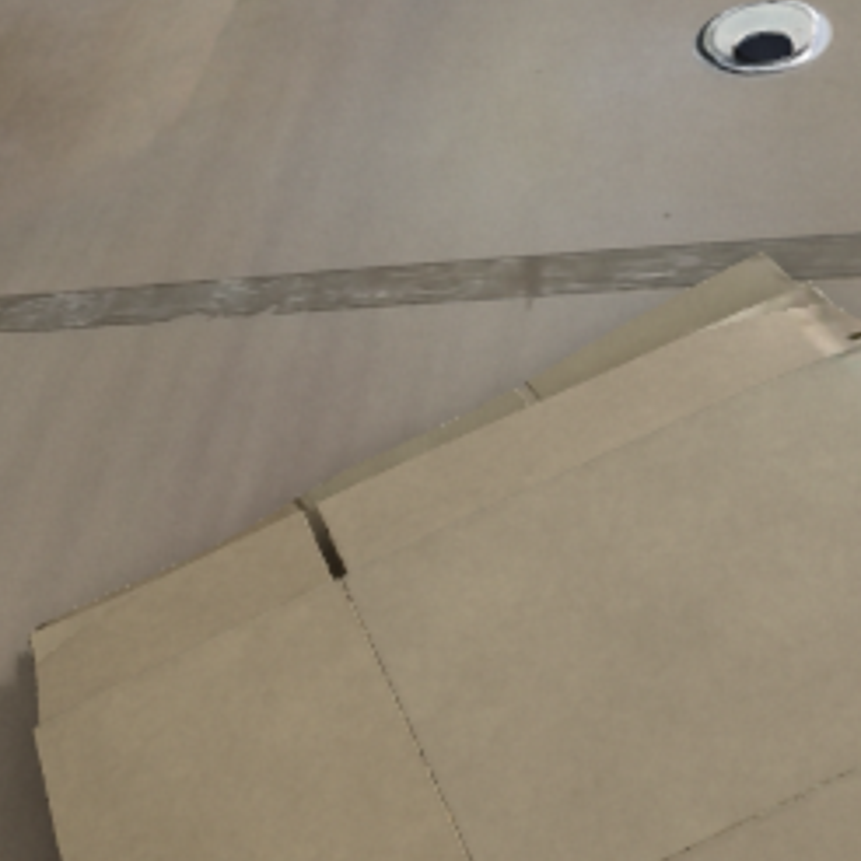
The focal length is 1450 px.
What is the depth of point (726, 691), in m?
0.401
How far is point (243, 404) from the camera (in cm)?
58.1
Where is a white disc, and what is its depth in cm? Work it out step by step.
Location: (722, 29)
Endpoints: (700, 33), (811, 33)
Apparent size = 811 − 700 = 111 px
Actual size ≈ 5.0 cm
Distance from the camera = focal length × actual size ÷ apparent size = 1450 × 5.0 ÷ 111 = 65.3 cm
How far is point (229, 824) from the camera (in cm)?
41.2
